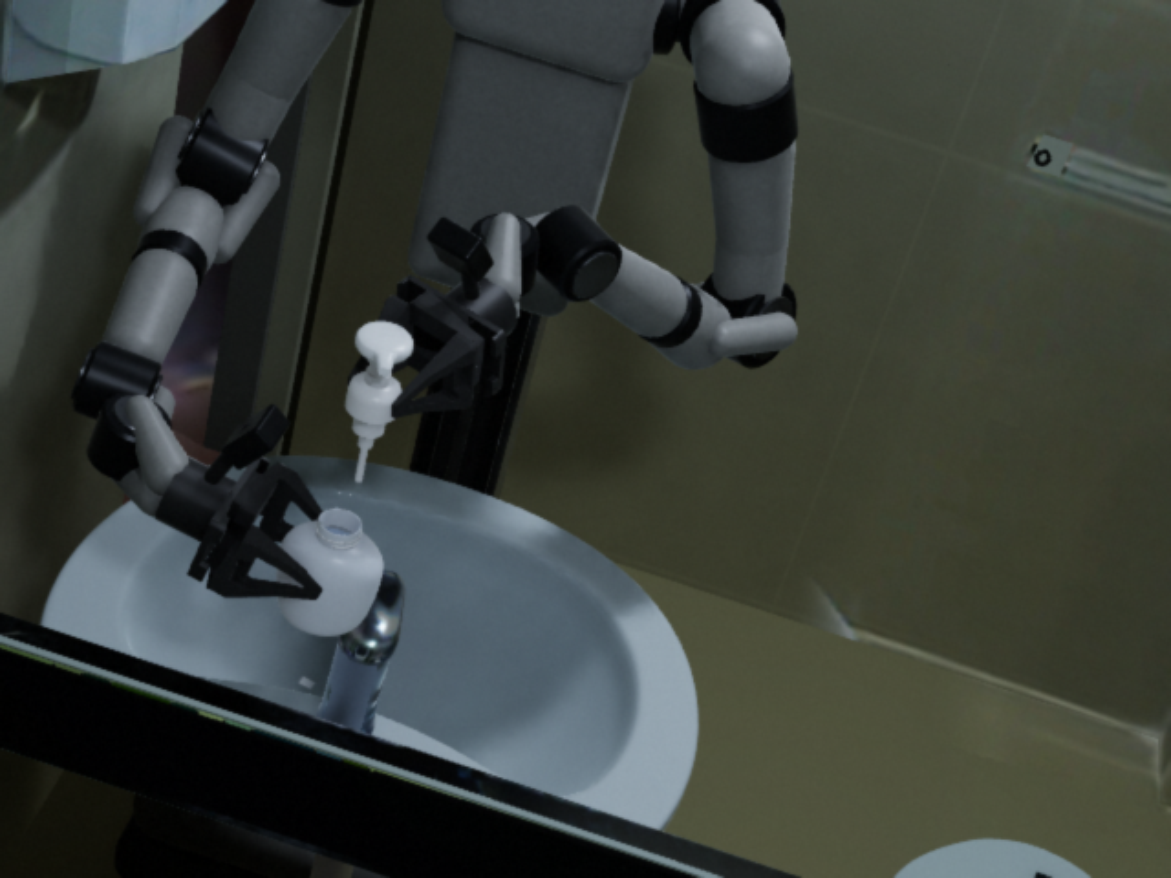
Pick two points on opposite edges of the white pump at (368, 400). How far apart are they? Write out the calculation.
Real size ≈ 3.6 cm
Edge pixels: (346, 395), (391, 406)
Size in the image = √((391 − 346)² + (406 − 395)²) = 46 px
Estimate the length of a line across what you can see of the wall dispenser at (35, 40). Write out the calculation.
Real size ≈ 4.5 cm
Edge pixels: (9, 38), (67, 43)
Size in the image = √((67 − 9)² + (43 − 38)²) = 58 px
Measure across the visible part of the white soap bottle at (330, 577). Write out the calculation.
Real size ≈ 10.4 cm
Edge pixels: (326, 636), (335, 508)
Size in the image = √((335 − 326)² + (636 − 508)²) = 128 px
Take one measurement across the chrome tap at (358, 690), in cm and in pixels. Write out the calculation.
Real size ≈ 4.7 cm
Edge pixels: (327, 681), (380, 697)
Size in the image = √((380 − 327)² + (697 − 681)²) = 55 px
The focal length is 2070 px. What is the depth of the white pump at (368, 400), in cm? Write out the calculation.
Distance = focal length × real size / size in the image = 2070 × 3.6 / 46 = 162.0 cm
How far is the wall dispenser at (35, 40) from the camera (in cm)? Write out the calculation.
Distance = focal length × real size / size in the image = 2070 × 4.5 / 58 = 160.6 cm
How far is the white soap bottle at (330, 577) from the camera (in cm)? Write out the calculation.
Distance = focal length × real size / size in the image = 2070 × 10.4 / 128 = 168.2 cm
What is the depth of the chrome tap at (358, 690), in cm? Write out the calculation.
Distance = focal length × real size / size in the image = 2070 × 4.7 / 55 = 176.9 cm
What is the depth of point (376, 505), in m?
2.061
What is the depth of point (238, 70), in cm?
185.1
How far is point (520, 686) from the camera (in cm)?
203.8
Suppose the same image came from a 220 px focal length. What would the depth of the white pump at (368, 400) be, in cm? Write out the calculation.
Distance = focal length × real size / size in the image = 220 × 3.6 / 46 = 17.2 cm
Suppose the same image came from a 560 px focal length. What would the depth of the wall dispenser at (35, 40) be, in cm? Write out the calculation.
Distance = focal length × real size / size in the image = 560 × 4.5 / 58 = 43.4 cm
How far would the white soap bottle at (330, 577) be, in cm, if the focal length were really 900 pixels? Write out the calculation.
Distance = focal length × real size / size in the image = 900 × 10.4 / 128 = 73.1 cm
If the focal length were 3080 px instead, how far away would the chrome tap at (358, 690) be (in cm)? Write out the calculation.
Distance = focal length × real size / size in the image = 3080 × 4.7 / 55 = 263.2 cm
